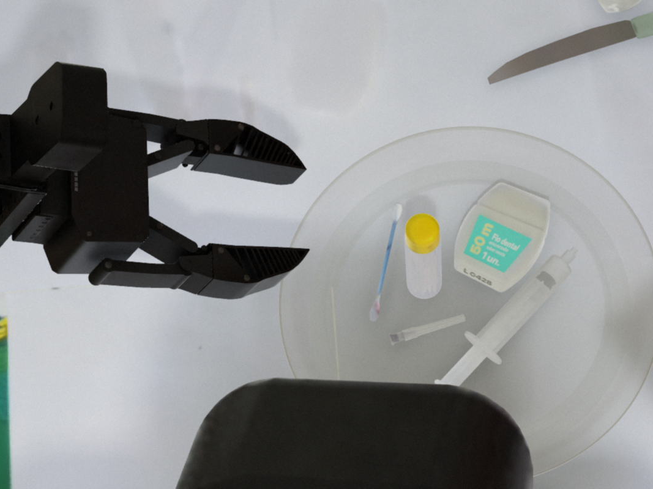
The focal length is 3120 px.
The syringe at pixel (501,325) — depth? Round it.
6 feet
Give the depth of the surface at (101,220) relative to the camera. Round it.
6 feet
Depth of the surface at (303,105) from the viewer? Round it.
7 feet
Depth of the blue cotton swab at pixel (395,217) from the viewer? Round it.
6 feet
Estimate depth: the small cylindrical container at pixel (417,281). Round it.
6 feet
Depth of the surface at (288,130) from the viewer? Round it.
7 feet
